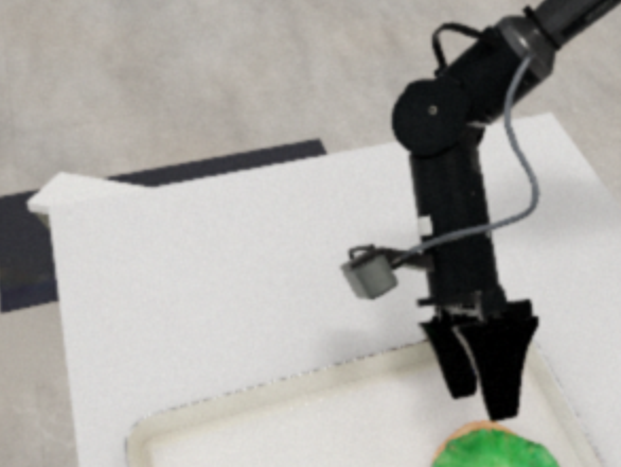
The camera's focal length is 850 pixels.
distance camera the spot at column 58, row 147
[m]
2.183 m
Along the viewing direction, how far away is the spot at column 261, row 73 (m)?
2.380 m
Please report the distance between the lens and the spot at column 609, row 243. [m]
0.880 m
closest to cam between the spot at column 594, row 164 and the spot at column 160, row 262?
the spot at column 160, row 262
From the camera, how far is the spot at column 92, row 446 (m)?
0.747 m
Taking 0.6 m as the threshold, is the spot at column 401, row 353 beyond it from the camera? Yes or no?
yes
